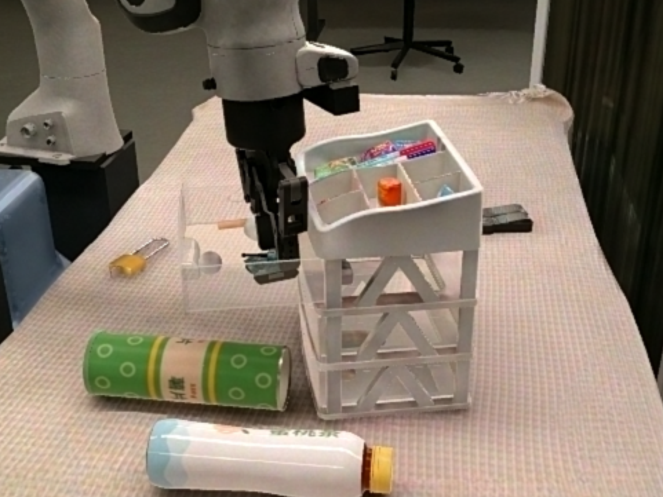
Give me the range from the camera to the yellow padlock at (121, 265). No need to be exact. 120 cm
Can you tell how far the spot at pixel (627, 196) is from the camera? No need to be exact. 196 cm
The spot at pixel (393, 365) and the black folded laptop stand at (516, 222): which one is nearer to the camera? the spot at pixel (393, 365)
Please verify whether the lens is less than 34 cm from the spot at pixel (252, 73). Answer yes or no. no
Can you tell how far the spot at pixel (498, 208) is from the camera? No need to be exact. 134 cm
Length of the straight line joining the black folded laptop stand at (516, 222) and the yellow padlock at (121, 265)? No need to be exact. 56 cm
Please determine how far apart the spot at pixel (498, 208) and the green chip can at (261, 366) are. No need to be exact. 57 cm
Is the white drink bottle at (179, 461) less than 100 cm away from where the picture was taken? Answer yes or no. yes
